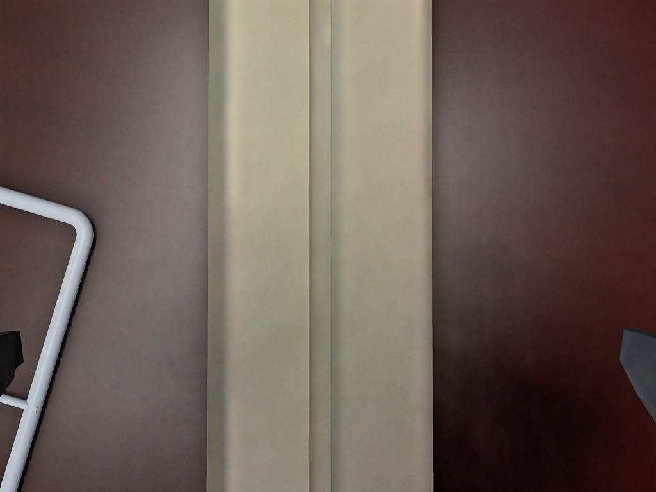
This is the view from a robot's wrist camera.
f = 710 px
depth reading for the spot at (x=337, y=81):
0.165 m
depth reading for the white wire grid panel at (x=28, y=420):
0.181 m
depth reading for the spot at (x=22, y=207):
0.183 m
